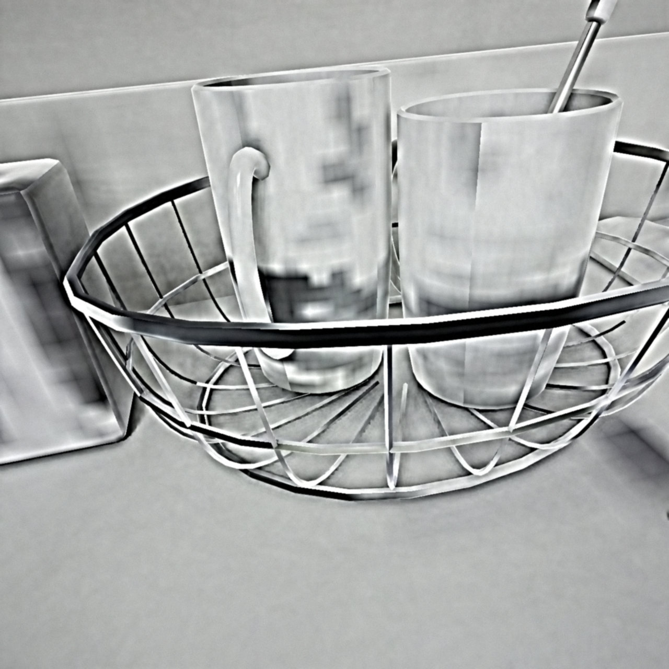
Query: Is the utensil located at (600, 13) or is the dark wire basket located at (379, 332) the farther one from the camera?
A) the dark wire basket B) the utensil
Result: B) the utensil
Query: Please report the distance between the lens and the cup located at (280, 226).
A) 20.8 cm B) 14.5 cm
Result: A) 20.8 cm
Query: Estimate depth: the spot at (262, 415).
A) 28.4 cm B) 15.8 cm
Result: B) 15.8 cm
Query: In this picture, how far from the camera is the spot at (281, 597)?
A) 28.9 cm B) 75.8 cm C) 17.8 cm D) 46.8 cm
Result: C) 17.8 cm
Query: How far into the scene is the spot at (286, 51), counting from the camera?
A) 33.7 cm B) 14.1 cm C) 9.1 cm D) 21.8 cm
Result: A) 33.7 cm
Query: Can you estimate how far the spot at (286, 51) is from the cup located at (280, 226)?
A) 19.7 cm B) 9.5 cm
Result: A) 19.7 cm
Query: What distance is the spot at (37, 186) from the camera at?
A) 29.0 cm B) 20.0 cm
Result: B) 20.0 cm
